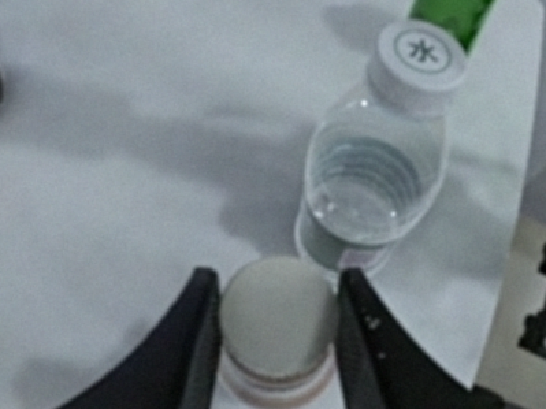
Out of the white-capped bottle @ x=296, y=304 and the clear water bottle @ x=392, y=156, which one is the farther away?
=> The clear water bottle
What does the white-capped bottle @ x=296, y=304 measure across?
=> 31 mm
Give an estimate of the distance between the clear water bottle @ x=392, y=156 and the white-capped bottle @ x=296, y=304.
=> 70 mm
